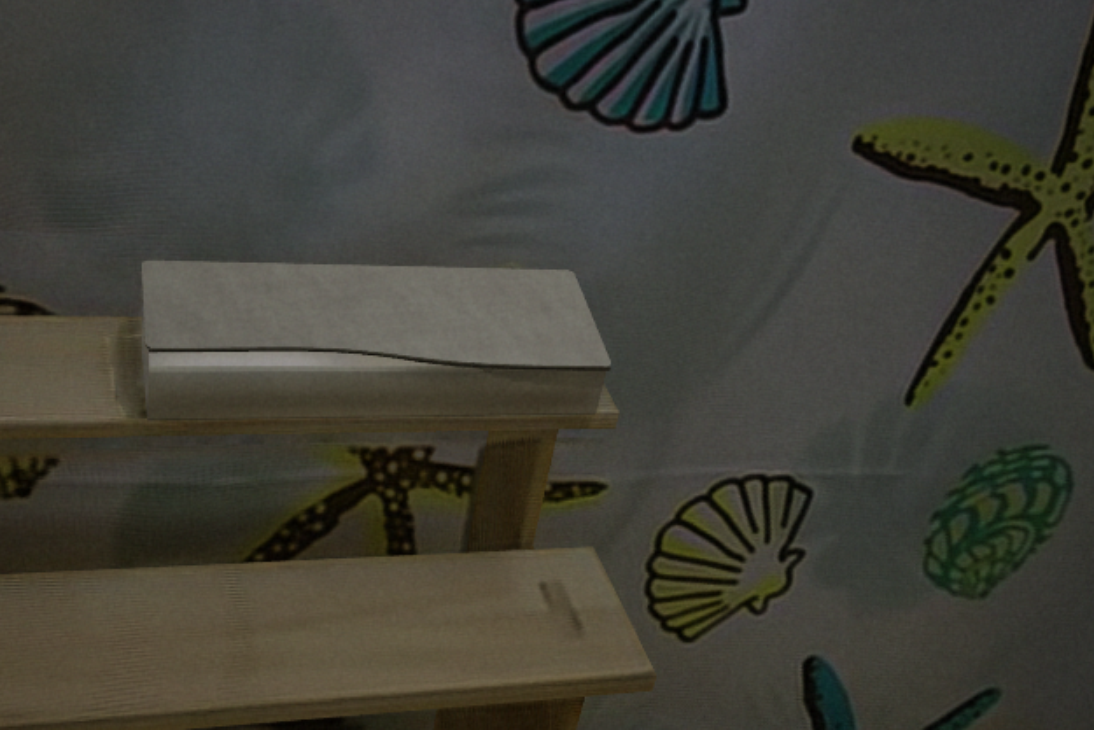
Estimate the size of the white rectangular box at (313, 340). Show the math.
Real size ~ 15.9 cm
Endpoints: (142, 340), (601, 340)
Apparent size = 601 - 142 = 459 px
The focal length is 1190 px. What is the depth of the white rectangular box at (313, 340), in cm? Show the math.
Depth = focal length * real size / apparent size = 1190 * 15.9 / 459 = 41.2 cm
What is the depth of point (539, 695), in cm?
39.5
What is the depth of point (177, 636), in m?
0.387
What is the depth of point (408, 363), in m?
0.400
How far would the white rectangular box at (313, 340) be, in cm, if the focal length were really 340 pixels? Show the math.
Depth = focal length * real size / apparent size = 340 * 15.9 / 459 = 11.8 cm
